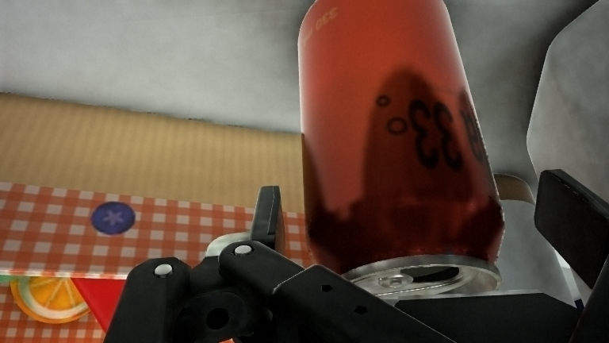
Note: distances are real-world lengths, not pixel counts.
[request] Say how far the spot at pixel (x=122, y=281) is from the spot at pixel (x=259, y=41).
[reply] The spot at pixel (x=122, y=281) and the spot at pixel (x=259, y=41) are 149 mm apart.
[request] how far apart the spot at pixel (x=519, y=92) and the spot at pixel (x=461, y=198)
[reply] In the real scene, the spot at pixel (x=519, y=92) and the spot at pixel (x=461, y=198) are separated by 154 mm, point to point.
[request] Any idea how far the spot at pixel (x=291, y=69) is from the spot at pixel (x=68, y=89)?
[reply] The spot at pixel (x=291, y=69) and the spot at pixel (x=68, y=89) sit about 113 mm from each other.
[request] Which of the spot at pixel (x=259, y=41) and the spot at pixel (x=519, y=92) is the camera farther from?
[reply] Out of the spot at pixel (x=259, y=41) and the spot at pixel (x=519, y=92), the one further from the camera is the spot at pixel (x=519, y=92).
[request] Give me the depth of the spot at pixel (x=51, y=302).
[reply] The photo places the spot at pixel (x=51, y=302) at a depth of 302 mm.
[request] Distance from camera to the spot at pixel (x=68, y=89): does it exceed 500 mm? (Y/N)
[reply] N
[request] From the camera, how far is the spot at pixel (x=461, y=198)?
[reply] The depth of the spot at pixel (x=461, y=198) is 134 mm.
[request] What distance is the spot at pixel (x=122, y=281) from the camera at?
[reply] The camera sees the spot at pixel (x=122, y=281) at a depth of 261 mm.
